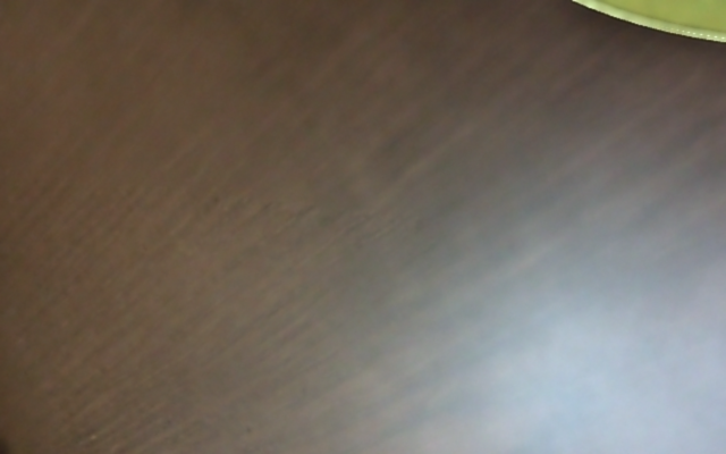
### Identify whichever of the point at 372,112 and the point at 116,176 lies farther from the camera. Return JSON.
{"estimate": "point at 116,176"}

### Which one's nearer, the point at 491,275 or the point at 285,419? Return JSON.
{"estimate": "point at 491,275"}

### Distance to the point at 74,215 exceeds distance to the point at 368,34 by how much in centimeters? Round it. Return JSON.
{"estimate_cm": 6}

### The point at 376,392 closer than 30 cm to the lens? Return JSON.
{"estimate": true}

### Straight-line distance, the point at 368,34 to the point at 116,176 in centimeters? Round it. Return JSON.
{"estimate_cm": 9}

